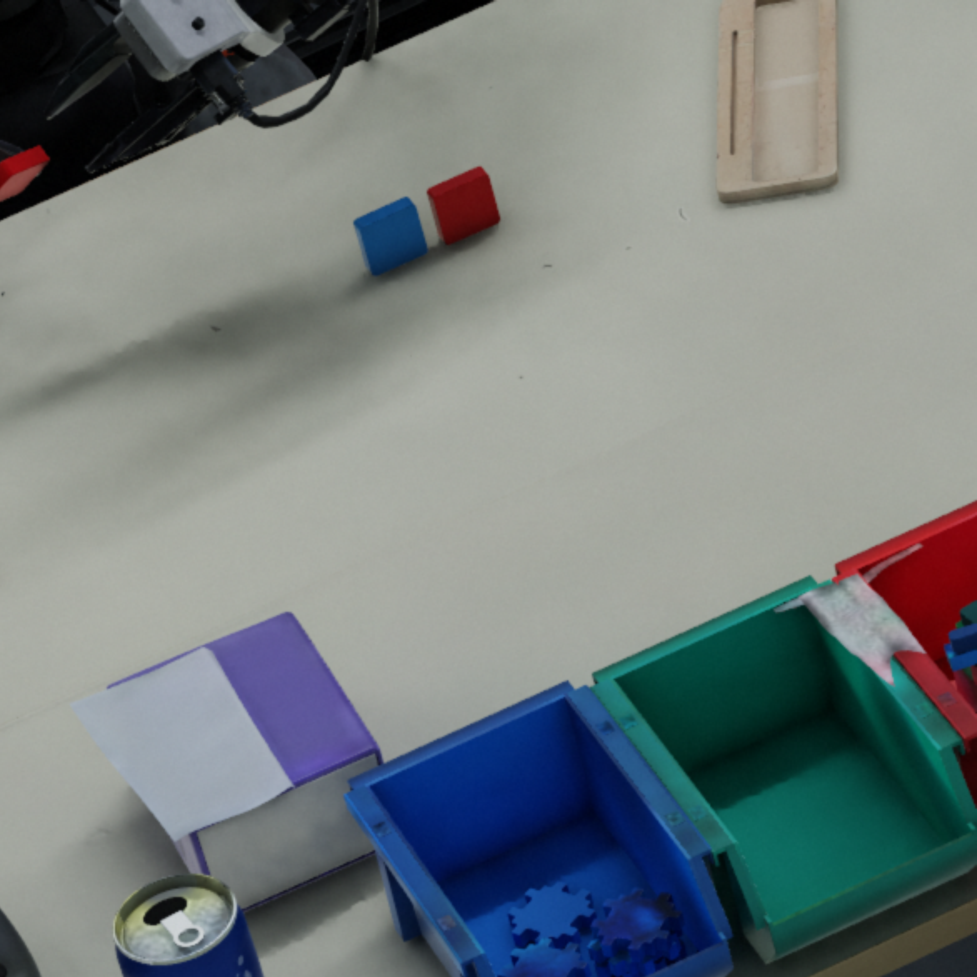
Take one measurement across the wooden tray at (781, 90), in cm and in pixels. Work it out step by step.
Actual size ≈ 6.6 cm
Edge pixels: (716, 101), (838, 101)
Size in the image = 838 - 716 = 122 px
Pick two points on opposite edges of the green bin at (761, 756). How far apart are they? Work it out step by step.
Actual size ≈ 12.2 cm
Edge pixels: (692, 820), (925, 694)
Size in the image = sqrt((925 - 692)^2 + (820 - 694)^2) = 265 px
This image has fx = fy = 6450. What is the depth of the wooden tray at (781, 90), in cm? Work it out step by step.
Depth = focal length * actual size / size in the image = 6450 * 6.6 / 122 = 348.9 cm
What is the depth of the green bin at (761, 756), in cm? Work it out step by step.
Depth = focal length * actual size / size in the image = 6450 * 12.2 / 265 = 296.9 cm
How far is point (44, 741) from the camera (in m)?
3.134
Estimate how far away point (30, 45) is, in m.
3.610
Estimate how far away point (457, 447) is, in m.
3.224
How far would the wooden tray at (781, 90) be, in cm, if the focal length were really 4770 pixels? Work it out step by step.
Depth = focal length * actual size / size in the image = 4770 * 6.6 / 122 = 258.0 cm
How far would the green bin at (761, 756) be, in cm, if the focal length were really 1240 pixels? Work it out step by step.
Depth = focal length * actual size / size in the image = 1240 * 12.2 / 265 = 57.1 cm
